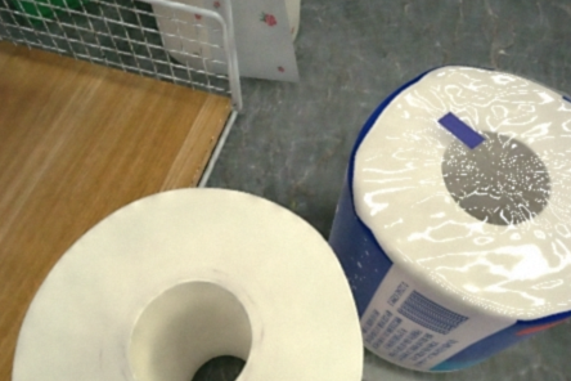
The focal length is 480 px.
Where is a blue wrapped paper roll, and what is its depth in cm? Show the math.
Pixel: (472, 209)
Edges: (417, 75), (541, 331)
Span in the image = √((541 − 417)² + (331 − 75)²) = 284 px
Real span ≈ 10.9 cm
Distance from the camera = focal length × real span / span in the image = 480 × 10.9 / 284 = 18.4 cm
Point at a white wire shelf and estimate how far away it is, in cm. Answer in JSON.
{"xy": [235, 93], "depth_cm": 31.9}
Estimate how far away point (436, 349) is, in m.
0.210
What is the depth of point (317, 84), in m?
0.349
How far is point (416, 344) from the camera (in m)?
0.214
